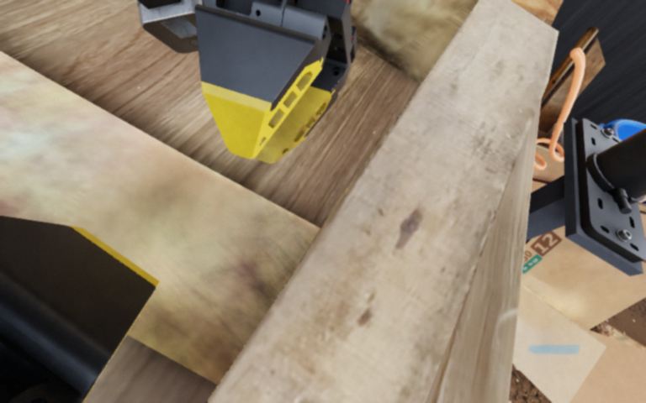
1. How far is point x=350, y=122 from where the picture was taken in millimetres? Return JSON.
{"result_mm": 283}
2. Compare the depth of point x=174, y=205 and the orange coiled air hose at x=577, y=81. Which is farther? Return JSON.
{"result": "orange coiled air hose at x=577, y=81"}
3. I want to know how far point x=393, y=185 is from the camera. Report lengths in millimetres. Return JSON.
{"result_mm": 159}
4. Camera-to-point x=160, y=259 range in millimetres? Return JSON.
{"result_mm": 160}
